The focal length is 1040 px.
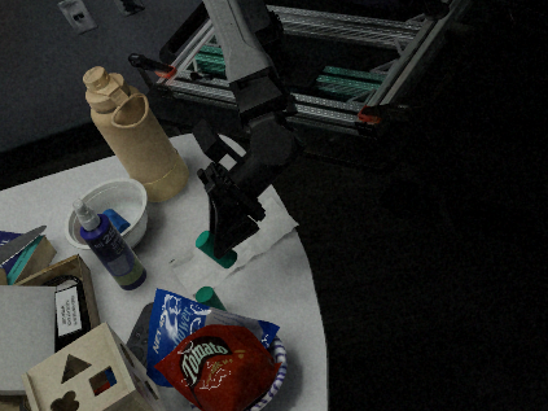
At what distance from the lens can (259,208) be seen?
148.3cm

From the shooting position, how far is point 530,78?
251.6cm

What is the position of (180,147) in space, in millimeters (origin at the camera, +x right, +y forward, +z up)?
(-169, 1889, 106)

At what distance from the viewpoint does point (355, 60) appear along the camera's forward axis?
186.0 centimetres

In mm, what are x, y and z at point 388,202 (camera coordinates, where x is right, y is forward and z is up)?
(278, 2560, 7)

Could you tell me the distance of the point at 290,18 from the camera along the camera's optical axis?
195.0 centimetres

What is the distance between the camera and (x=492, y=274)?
242.9cm

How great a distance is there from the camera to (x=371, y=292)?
2524 millimetres

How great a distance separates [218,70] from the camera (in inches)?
77.62

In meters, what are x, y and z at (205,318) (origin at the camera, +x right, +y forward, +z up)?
(-0.097, 1.469, -0.158)

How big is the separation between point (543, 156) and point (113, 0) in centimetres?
127.9

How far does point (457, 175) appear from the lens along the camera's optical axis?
2389mm

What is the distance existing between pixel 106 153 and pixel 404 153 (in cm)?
176.0

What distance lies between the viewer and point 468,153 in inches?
106.66
